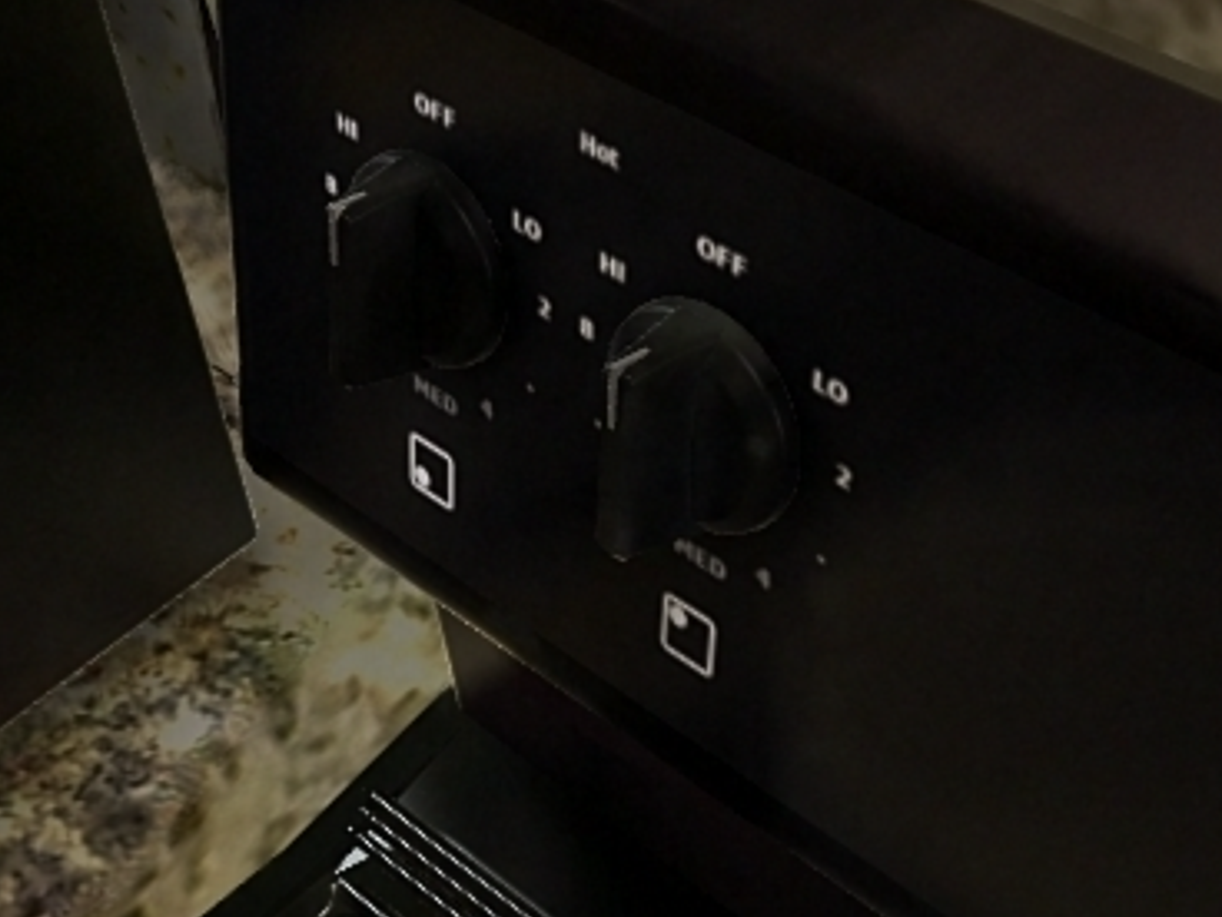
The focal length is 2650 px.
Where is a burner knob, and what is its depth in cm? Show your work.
Position in the image: (675, 363)
Opposite edges: (601, 426), (799, 435)
Size in the image = sqrt((799 - 601)**2 + (435 - 426)**2) = 198 px
Real size ~ 3.3 cm
Depth = focal length * real size / size in the image = 2650 * 3.3 / 198 = 44.2 cm
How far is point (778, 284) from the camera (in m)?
0.437
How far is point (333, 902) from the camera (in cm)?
68.3
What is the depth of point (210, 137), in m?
0.822
